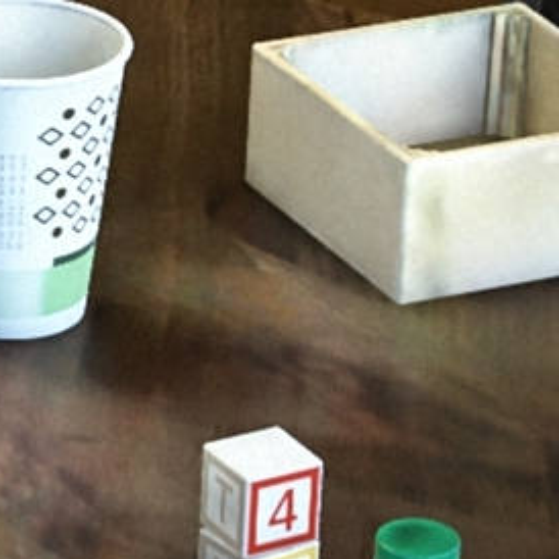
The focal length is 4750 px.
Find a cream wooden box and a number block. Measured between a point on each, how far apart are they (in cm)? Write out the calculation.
Cream wooden box: pixel (396, 135), depth: about 200.8 cm
Number block: pixel (272, 500), depth: about 163.7 cm
Difference across the image: about 18.5 cm
Depth difference = 200.8 - 163.7 = 37.1 cm
Straight-line distance = sqrt(difference across the image^2 + depth difference^2) = sqrt(18.5^2 + 37.1^2) = 41.5 cm
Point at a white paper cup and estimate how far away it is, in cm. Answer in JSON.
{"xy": [35, 209], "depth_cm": 182.5}
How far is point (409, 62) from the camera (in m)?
1.99
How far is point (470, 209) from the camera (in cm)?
188.1
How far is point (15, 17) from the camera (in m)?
1.87
